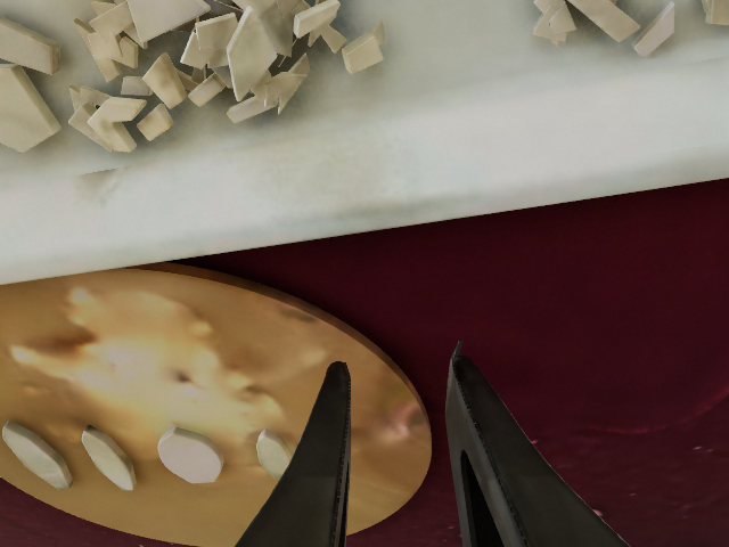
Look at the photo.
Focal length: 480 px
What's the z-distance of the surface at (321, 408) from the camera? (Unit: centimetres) 8.9 cm
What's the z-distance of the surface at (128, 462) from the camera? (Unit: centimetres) 21.2 cm
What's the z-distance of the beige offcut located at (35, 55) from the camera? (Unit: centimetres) 10.4 cm
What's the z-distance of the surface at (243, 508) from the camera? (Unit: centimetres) 24.2 cm
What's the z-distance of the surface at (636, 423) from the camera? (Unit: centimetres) 19.3 cm
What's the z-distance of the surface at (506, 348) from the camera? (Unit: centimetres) 16.8 cm
